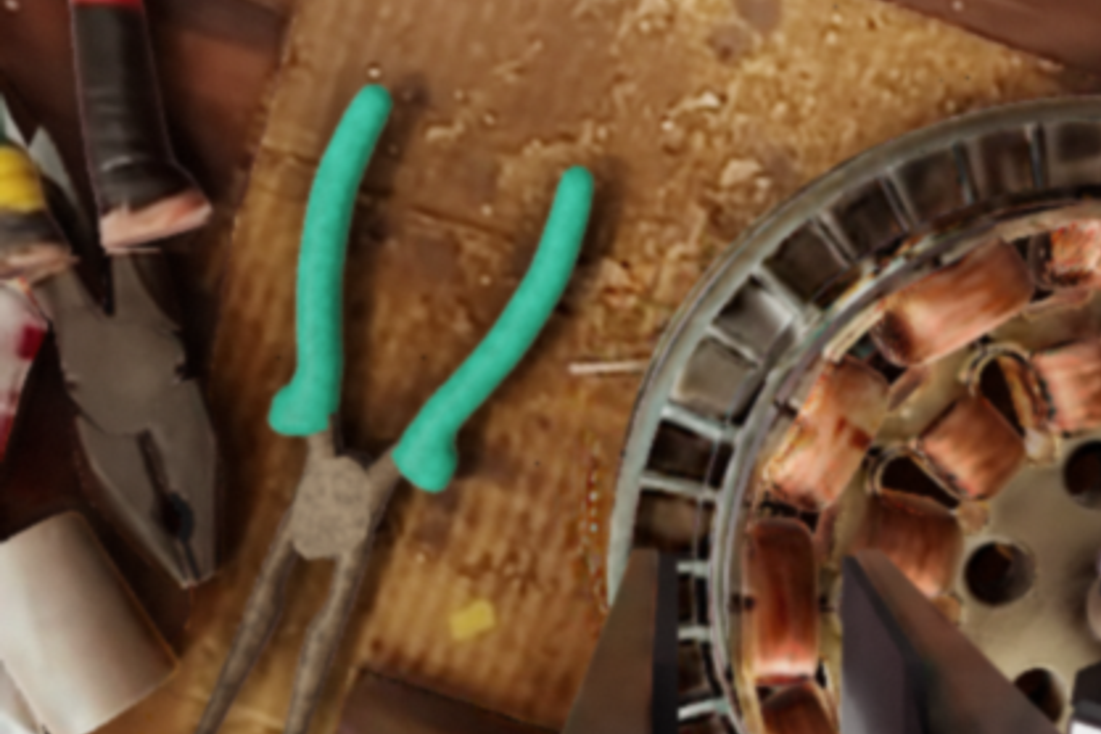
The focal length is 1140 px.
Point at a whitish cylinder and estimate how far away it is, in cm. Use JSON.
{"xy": [80, 627], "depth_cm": 24.0}
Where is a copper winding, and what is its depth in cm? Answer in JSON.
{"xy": [774, 598], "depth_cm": 19.0}
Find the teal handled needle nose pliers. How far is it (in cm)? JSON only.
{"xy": [323, 500], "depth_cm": 25.4}
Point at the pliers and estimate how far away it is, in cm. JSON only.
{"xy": [135, 178], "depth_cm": 24.6}
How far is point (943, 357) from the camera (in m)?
0.196
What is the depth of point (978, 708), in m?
0.112
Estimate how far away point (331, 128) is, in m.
0.260
